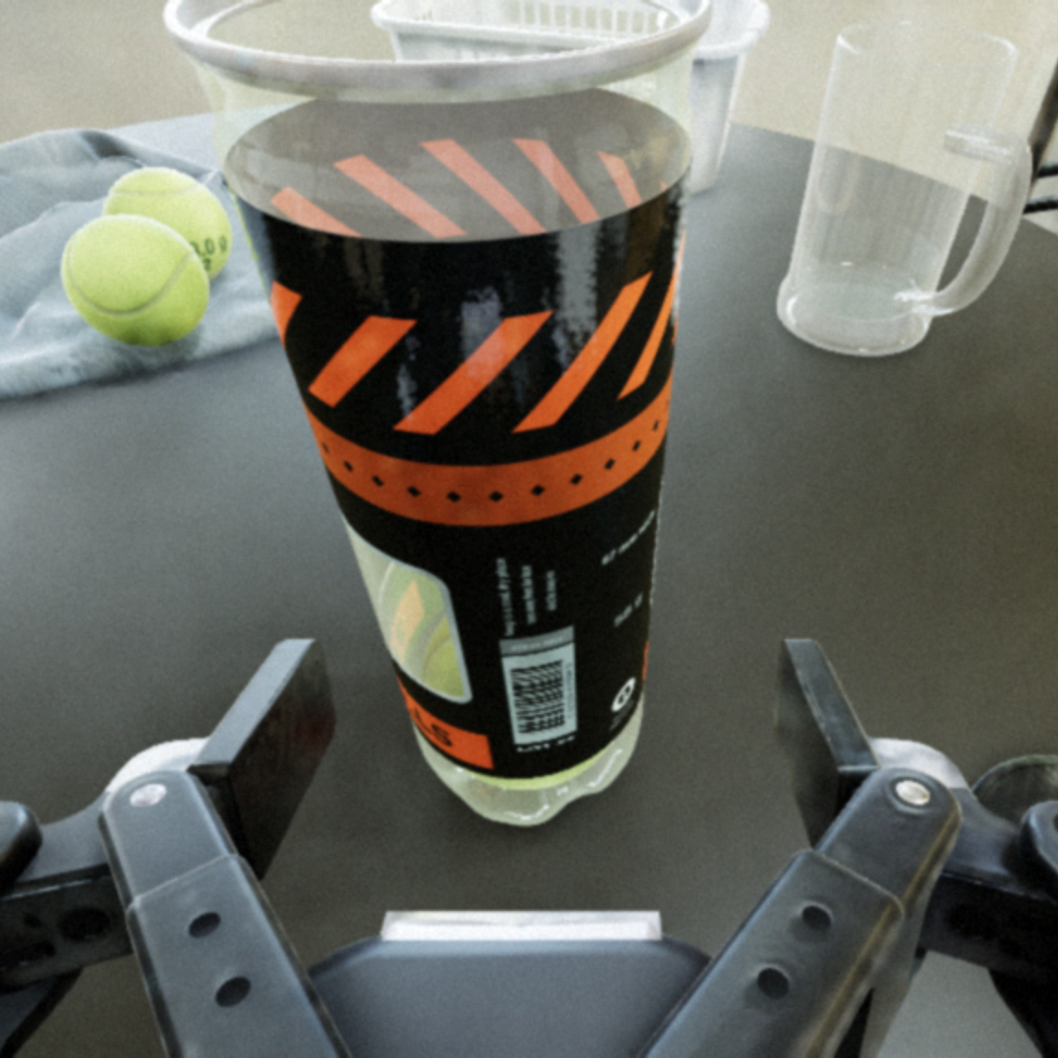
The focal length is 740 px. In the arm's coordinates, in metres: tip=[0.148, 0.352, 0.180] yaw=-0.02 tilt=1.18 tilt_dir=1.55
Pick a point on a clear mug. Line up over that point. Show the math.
Clear mug: pixel (877, 129)
Spot straight below the gripper: (570, 851)
Offset right in the picture ≈ 0.141 m
Offset up in the picture ≈ 0.297 m
Picture right, in the arm's axes = (cos(yaw), sin(yaw)) = (cos(-0.02), sin(-0.02)) = (1.000, -0.020)
Picture up, in the arm's axes = (-sin(yaw), cos(yaw)) = (0.020, 1.000)
Move = offset right × picture right + offset up × picture up = 0.141 × (1.000, -0.020) + 0.297 × (0.020, 1.000) = (0.147, 0.294) m
Target = tip + move = (0.148, 0.352) + (0.147, 0.294) = (0.295, 0.646) m
Length of the move = √(0.147² + 0.294²) = 0.329 m
Lined up before the move (within 0.02 m)? 0.329 ≥ 0.02, so no
